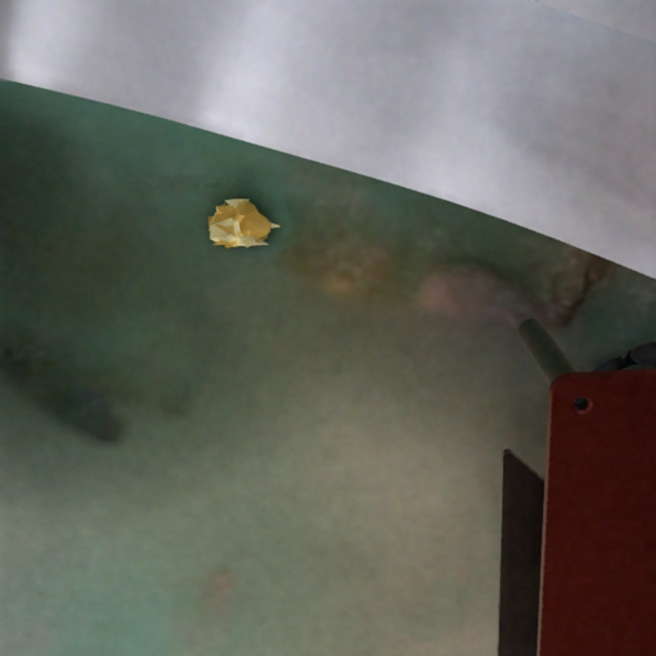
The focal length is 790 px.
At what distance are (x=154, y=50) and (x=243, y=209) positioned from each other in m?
0.47

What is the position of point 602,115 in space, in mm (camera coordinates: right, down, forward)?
(74, -58, 213)

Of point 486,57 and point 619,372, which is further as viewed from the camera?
point 619,372

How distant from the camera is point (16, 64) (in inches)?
8.71

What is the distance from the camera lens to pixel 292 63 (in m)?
0.21

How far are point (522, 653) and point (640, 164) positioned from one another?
623mm

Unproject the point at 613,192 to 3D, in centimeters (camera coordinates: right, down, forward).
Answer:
(7.8, -3.7, 21.5)

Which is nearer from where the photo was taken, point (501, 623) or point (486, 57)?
point (486, 57)

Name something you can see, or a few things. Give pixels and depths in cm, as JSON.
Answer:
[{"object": "crumpled yellow wad", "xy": [228, 228], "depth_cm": 68.2}]

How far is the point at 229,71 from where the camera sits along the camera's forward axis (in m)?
0.22

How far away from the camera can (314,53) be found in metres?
0.21

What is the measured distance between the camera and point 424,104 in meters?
0.21

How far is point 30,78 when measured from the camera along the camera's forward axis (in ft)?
0.73

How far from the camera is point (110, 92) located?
22.3cm

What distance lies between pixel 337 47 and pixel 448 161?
0.142ft

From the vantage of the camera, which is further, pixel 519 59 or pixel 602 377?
pixel 602 377

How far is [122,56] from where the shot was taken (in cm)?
21.8

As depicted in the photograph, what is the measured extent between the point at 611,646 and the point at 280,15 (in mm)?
508
